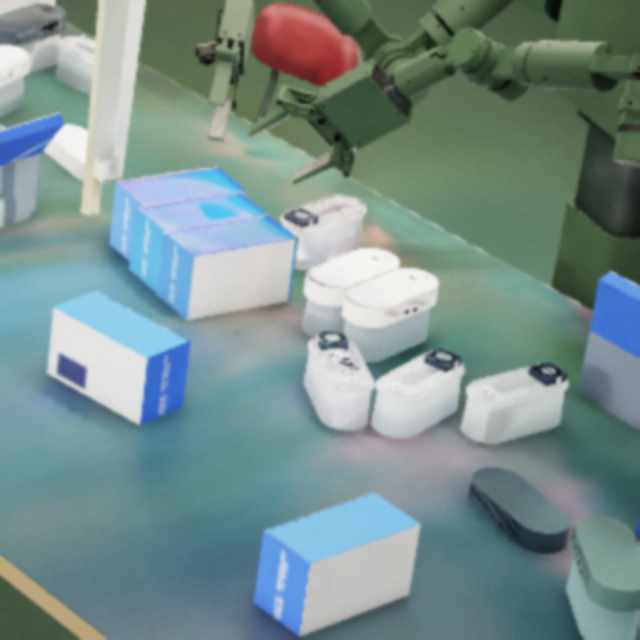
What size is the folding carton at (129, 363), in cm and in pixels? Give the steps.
Actual size ≈ 20.0 cm
Endpoints: (52, 322), (183, 392)
Size in the image = √((183 - 52)² + (392 - 322)²) = 149 px
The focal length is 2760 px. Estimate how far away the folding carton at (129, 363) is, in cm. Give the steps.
Distance = focal length × actual size / size in the image = 2760 × 20.0 / 149 = 370.5 cm
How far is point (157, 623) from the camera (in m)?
3.21
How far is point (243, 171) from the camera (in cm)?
438.6
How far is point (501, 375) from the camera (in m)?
3.71
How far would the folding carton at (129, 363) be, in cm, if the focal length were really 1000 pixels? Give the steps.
Distance = focal length × actual size / size in the image = 1000 × 20.0 / 149 = 134.2 cm
